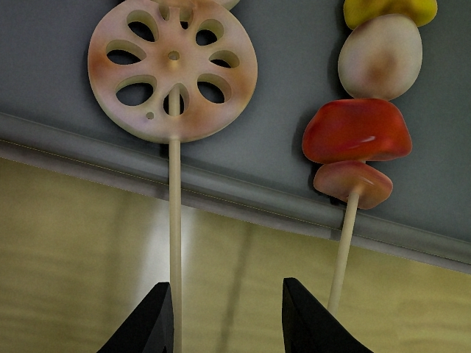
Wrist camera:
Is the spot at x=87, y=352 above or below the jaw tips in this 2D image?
Below.
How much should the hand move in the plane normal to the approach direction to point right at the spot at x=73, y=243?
6.8 cm to the left, then 4.7 cm down.
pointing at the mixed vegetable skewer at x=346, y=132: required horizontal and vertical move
4.2 cm to the right, then 1.8 cm up.
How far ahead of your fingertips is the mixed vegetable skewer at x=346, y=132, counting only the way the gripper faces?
6.0 cm.
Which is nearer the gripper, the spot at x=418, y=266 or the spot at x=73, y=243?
The spot at x=73, y=243.
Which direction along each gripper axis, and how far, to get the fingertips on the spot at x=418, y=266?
11.0 cm to the right, then 9.0 cm down, then 11.9 cm forward.
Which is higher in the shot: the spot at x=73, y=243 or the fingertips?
The spot at x=73, y=243.
